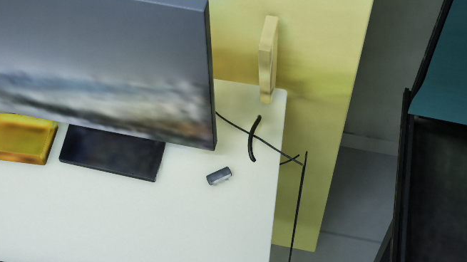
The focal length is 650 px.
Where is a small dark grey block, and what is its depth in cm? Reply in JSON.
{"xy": [226, 170], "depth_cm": 106.1}
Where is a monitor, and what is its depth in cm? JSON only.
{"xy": [96, 40], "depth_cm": 86.8}
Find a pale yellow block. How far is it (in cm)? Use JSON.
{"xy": [267, 34], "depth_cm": 99.9}
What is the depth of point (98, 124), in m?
1.05
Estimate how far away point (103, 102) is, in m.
0.99
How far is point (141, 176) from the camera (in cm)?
106.0
